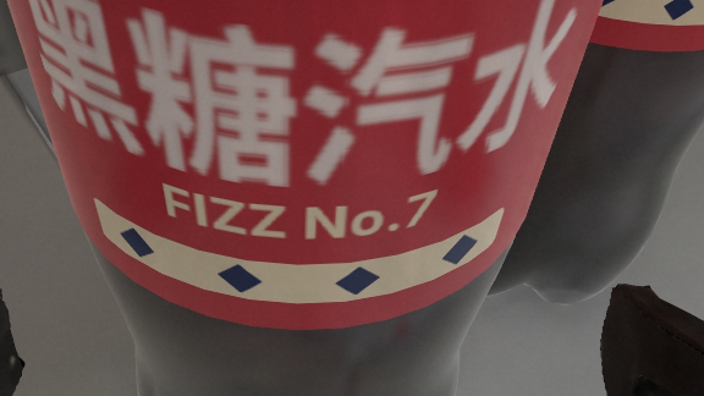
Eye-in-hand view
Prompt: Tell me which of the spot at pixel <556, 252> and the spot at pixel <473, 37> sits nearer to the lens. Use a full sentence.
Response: For the spot at pixel <556, 252> versus the spot at pixel <473, 37>, closer to the camera is the spot at pixel <473, 37>.

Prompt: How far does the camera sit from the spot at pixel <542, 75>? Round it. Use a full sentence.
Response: The distance from the camera to the spot at pixel <542, 75> is 8 centimetres.

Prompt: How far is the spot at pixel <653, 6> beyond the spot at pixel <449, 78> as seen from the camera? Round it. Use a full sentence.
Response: The spot at pixel <653, 6> is more remote from the camera than the spot at pixel <449, 78> by 8 centimetres.

